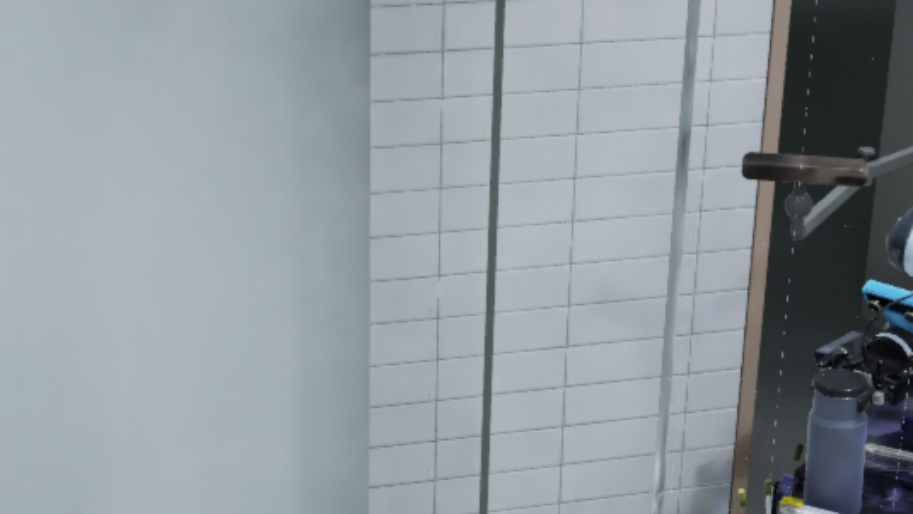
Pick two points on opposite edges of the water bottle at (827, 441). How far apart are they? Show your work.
Actual span: about 8.2 cm
Endpoints: (807, 440), (865, 444)
Span in the image = sqrt((865 - 807)^2 + (444 - 440)^2) = 58 px
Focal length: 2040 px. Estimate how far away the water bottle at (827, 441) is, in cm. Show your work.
Depth = focal length * actual span / span in the image = 2040 * 8.2 / 58 = 288.4 cm
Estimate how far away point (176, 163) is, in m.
3.183
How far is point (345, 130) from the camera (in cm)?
324.6
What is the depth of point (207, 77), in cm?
314.2
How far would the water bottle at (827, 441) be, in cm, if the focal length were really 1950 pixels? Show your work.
Depth = focal length * actual span / span in the image = 1950 * 8.2 / 58 = 275.7 cm
